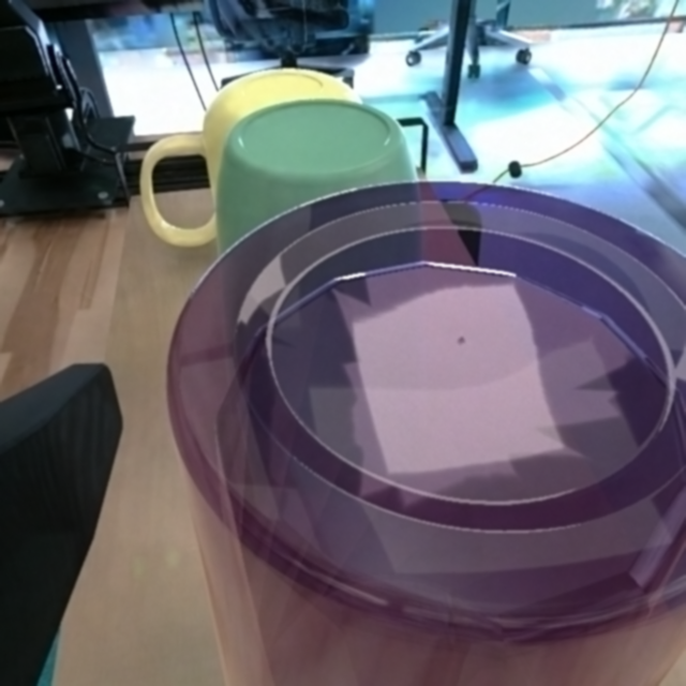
Input: Determine whether the surface at (86, 339) is located at a distance greater than 90cm from the camera.
Output: no
Input: How far into the scene is the surface at (317, 76), counting from the camera (centimetres)?
Output: It's roughly 29.0cm from the lens.
Input: Quick one: depth of the surface at (76, 614) (centimetres)?
Output: Around 19.5cm.
Input: Tell me the depth offset from the surface at (218, 197) to the surface at (30, 211). Measure in centimetres.
Output: About 46.8cm further away.
Input: Roughly how far is the surface at (86, 339) from the surface at (76, 614) in the actual scene (centimetres)?
Output: Roughly 35.0cm.
